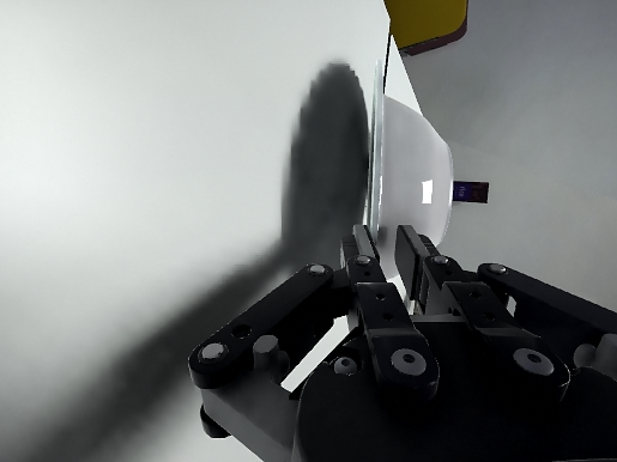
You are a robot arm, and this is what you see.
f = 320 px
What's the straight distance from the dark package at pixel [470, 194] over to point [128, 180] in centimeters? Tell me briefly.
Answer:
Best guess: 167.8 centimetres.
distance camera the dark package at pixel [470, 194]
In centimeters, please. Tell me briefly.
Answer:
152.3 centimetres or so.
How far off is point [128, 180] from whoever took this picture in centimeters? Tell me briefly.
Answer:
Maybe 7.9 centimetres.
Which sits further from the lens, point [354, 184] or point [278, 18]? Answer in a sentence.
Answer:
Point [354, 184] is further.
